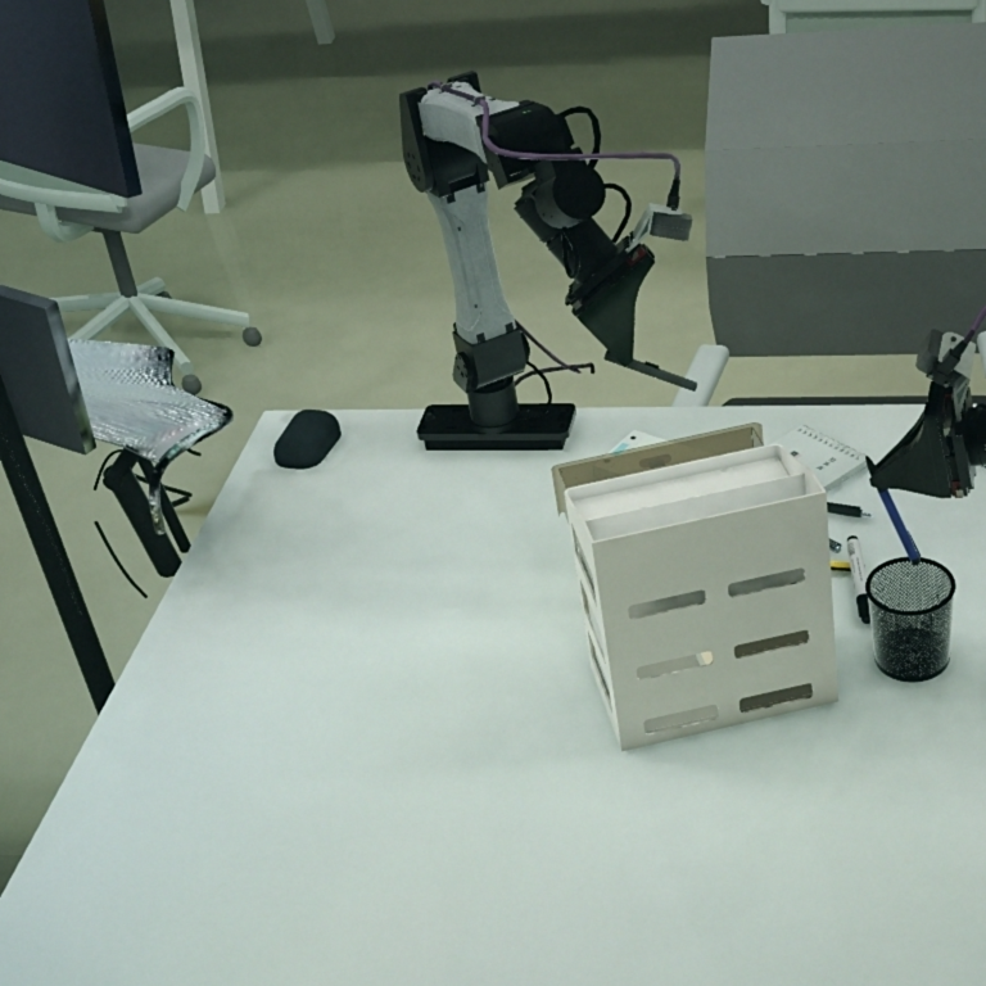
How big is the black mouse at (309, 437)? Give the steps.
Real span ≈ 9.4 cm
Edges: (288, 468), (327, 411)
Apparent span = √((327 − 288)² + (468 − 411)²) = 69 px
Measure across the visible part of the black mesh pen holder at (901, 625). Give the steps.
Real span ≈ 8.0 cm
Edges: (870, 616), (951, 622)
Apparent span = √((951 − 870)² + (622 − 616)²) = 81 px
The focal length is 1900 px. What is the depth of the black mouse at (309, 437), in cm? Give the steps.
Distance = focal length × real span / apparent span = 1900 × 9.4 / 69 = 258.8 cm
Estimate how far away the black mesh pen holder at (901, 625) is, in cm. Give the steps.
Distance = focal length × real span / apparent span = 1900 × 8.0 / 81 = 187.7 cm
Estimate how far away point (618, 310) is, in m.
1.997
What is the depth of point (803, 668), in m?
1.911
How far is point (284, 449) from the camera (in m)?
2.446
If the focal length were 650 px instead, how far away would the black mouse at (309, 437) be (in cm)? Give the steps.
Distance = focal length × real span / apparent span = 650 × 9.4 / 69 = 88.6 cm
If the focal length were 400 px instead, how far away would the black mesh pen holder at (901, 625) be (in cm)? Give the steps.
Distance = focal length × real span / apparent span = 400 × 8.0 / 81 = 39.5 cm
